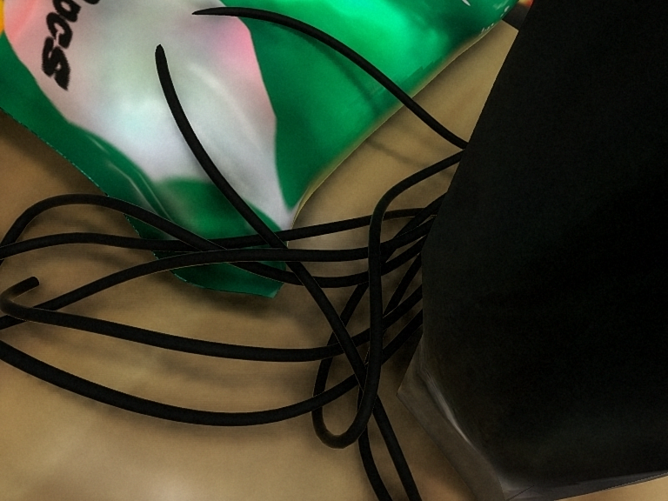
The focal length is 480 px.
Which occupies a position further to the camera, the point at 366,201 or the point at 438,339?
the point at 366,201

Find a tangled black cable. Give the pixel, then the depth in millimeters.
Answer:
(31,214), 143 millimeters

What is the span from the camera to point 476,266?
73mm

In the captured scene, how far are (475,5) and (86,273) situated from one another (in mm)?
197

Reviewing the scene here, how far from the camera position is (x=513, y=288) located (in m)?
0.063

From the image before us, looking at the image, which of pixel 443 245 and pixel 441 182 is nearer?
pixel 443 245

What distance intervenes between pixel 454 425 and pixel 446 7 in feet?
0.578

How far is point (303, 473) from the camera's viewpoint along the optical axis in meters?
0.132

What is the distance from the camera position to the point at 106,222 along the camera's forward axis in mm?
154

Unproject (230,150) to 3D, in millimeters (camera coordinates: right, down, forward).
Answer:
(-30, -30, 142)

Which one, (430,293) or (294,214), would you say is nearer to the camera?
(430,293)

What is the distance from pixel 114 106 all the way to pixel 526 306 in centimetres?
12.6

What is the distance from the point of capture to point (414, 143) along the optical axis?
0.656 feet

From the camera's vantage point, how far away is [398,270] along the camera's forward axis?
16.9 centimetres

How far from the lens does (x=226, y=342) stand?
0.144 metres

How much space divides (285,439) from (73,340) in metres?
0.066

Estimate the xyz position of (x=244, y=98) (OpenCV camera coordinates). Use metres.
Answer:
(-0.027, -0.047, 0.148)

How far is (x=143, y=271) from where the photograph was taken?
125 millimetres
